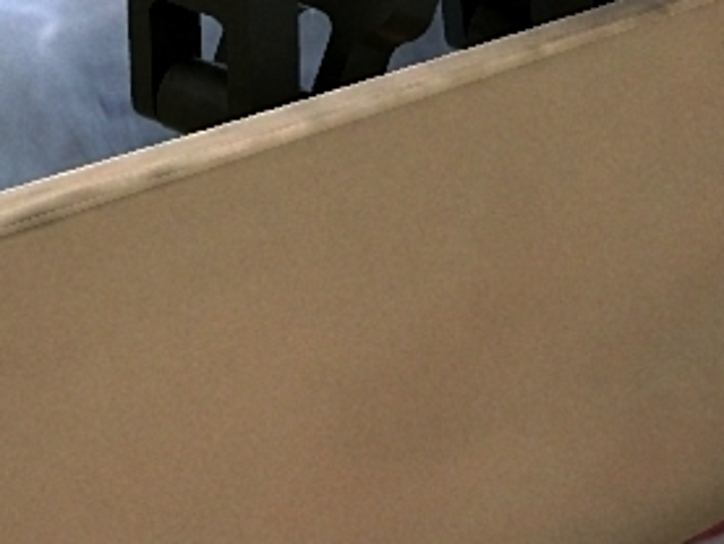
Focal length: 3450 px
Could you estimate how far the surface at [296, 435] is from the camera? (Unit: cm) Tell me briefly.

Estimated at 51.2 cm.

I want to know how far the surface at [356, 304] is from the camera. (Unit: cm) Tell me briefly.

Around 51.5 cm.

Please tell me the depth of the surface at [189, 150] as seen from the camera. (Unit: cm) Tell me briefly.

Looks like 47.9 cm.

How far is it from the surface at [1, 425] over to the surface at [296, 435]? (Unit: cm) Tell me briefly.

The distance is about 6.6 cm.

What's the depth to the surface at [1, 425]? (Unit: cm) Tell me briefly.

Approximately 45.8 cm.

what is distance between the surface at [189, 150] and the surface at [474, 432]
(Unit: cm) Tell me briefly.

Roughly 9.3 cm in a straight line.

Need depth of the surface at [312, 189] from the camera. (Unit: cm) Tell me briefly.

Somewhere near 49.8 cm.

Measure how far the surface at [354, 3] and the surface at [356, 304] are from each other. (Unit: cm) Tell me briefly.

Looks like 5.2 cm.

